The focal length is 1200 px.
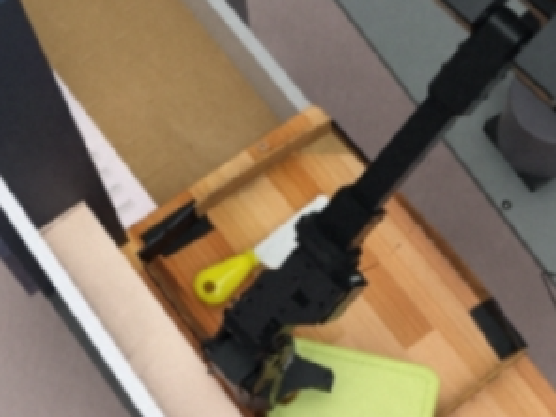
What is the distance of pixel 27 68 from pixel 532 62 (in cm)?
30.3

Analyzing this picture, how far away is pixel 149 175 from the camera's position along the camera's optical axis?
1195 mm

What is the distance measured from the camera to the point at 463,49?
0.710m

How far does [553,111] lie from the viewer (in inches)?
38.72

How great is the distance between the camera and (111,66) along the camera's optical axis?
123.8 cm

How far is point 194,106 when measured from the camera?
1.220 m

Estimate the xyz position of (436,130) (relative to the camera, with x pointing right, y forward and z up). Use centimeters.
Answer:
(9.7, 72.6, 4.7)

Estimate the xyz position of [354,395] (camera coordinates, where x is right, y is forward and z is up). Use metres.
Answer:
(0.060, 0.944, -0.147)

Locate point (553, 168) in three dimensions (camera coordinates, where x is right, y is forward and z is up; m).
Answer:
(0.237, 1.023, 0.035)

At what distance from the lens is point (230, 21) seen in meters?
1.162

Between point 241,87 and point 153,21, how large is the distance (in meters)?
0.119

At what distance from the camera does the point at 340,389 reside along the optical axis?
94.6 cm

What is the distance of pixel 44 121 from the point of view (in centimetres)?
80.1

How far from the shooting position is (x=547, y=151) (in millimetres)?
991
